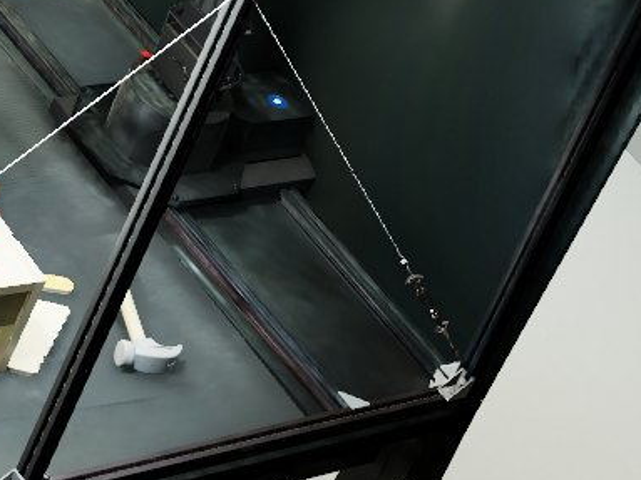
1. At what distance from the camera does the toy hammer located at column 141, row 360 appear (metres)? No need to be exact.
approximately 3.0m
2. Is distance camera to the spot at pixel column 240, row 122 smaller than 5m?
yes
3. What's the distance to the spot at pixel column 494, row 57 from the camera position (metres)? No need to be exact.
approximately 3.1m
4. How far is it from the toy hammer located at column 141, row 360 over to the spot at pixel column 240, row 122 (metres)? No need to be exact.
approximately 0.4m
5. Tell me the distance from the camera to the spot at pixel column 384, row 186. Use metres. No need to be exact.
approximately 3.3m
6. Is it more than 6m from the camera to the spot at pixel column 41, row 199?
no
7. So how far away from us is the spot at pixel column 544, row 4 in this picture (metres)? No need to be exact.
approximately 3.0m
